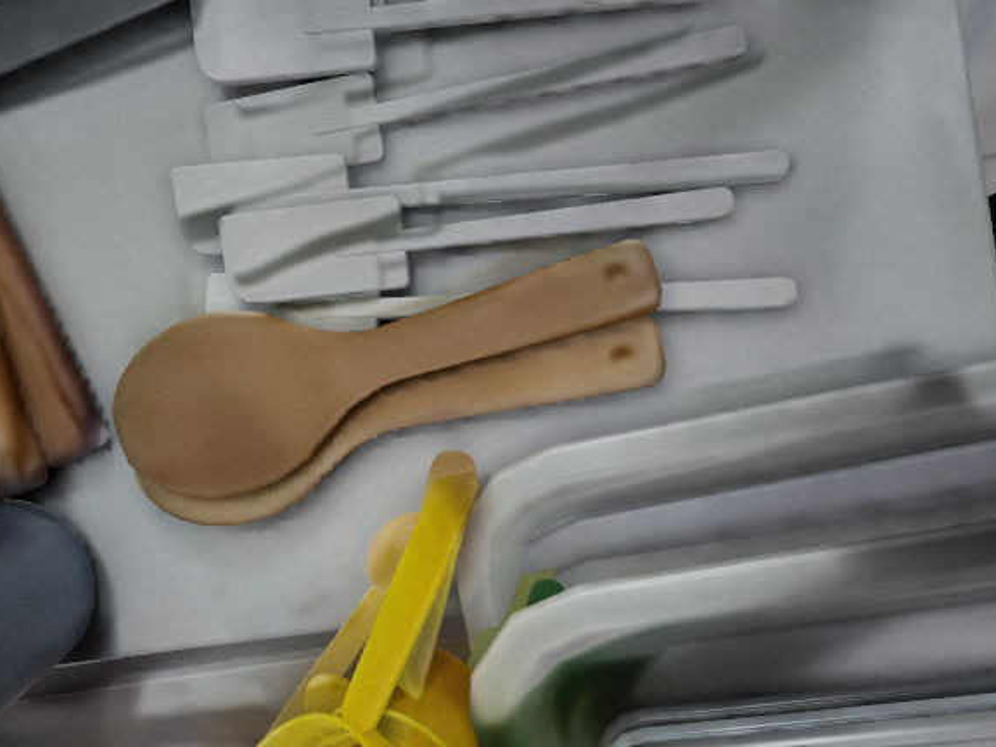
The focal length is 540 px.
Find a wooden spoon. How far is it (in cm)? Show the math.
Location: (223, 374)
Edge pixels: (116, 431), (662, 294)
Span in pixels = √((662 - 116)² + (431 - 294)²) = 563 px
Real span ≈ 23.0 cm
Distance from the camera = focal length · real span / span in pixels = 540 · 23.0 / 563 = 22.1 cm
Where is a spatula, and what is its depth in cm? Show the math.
Location: (310, 267)
Edge pixels: (225, 262), (733, 202)
Span in pixels = √((733 - 225)² + (262 - 202)²) = 512 px
Real span ≈ 20.8 cm
Distance from the camera = focal length · real span / span in pixels = 540 · 20.8 / 512 = 21.9 cm
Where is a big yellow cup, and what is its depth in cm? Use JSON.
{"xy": [389, 626], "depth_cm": 17.7}
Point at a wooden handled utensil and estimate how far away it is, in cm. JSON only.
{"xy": [16, 305], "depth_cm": 24.0}
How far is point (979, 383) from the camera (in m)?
0.20
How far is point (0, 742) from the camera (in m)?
0.26
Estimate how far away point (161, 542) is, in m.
0.25
